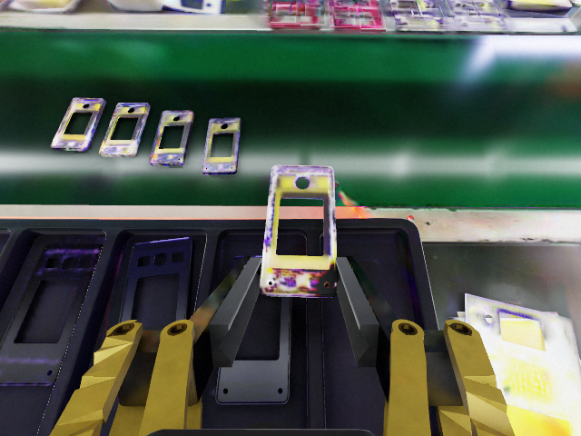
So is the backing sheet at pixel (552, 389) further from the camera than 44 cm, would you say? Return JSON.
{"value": false}

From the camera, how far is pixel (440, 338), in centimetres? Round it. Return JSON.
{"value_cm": 7}

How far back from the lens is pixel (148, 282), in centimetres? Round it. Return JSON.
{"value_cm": 19}

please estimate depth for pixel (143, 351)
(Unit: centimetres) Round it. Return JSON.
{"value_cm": 7}

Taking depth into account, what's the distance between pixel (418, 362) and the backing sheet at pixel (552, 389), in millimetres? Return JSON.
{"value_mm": 307}

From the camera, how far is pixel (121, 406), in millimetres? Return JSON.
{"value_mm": 79}

